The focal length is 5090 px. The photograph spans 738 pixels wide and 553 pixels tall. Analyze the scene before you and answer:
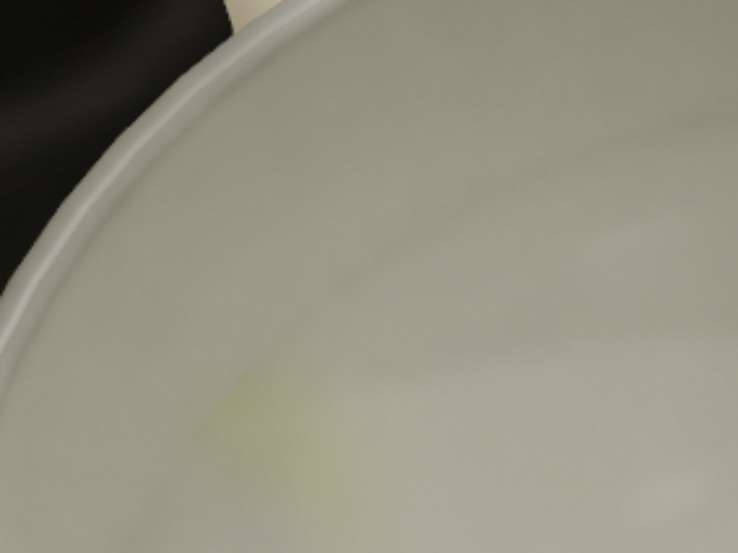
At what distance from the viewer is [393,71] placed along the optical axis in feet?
1.313

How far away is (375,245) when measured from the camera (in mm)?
406

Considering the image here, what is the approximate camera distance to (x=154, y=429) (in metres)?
0.392

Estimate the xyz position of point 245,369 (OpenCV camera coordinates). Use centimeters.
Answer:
(-1.0, 0.7, 40.0)

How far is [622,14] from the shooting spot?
1.339 ft

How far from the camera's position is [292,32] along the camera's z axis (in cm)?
39.1

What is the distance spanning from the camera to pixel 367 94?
40.0 centimetres

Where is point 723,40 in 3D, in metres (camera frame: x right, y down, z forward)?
(0.029, -0.019, 0.412)

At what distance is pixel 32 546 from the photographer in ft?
1.238

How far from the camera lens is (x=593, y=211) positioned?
1.359 feet

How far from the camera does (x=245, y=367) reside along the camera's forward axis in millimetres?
400

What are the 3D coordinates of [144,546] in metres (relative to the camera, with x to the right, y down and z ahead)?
(-0.017, 0.021, 0.391)
